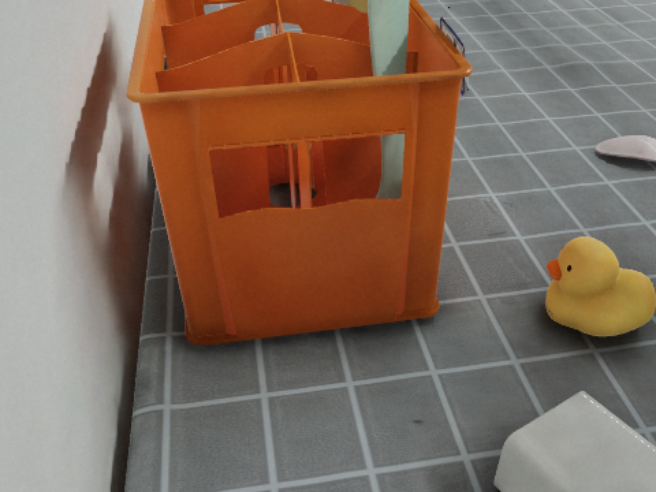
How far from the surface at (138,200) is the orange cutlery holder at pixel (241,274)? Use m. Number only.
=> 0.170
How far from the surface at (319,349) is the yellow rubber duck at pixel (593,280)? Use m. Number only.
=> 0.131
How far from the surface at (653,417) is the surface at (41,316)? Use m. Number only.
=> 0.246
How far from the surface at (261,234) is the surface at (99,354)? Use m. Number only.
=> 0.084
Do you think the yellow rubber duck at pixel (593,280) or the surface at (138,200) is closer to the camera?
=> yellow rubber duck at pixel (593,280)
